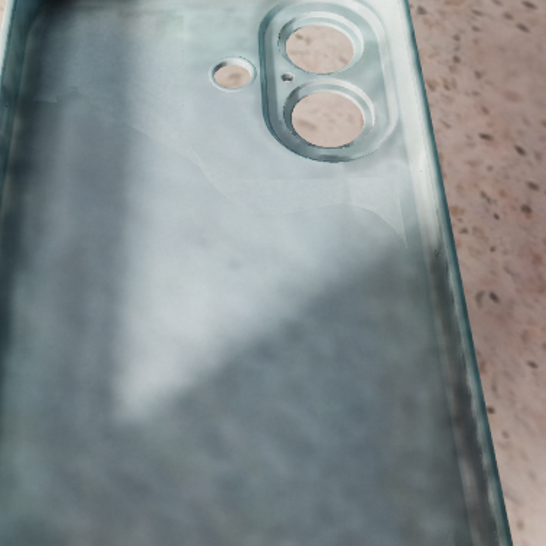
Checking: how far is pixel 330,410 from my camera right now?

The distance between the lens and pixel 330,410 is 4.3 inches.

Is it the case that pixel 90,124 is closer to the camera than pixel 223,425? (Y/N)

N

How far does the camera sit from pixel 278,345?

The range from the camera to pixel 278,345 is 4.4 inches.

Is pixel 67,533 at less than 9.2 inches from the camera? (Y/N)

Y

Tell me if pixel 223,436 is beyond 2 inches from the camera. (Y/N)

Y

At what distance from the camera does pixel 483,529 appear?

From where the picture was taken, pixel 483,529 is about 3.9 inches away.

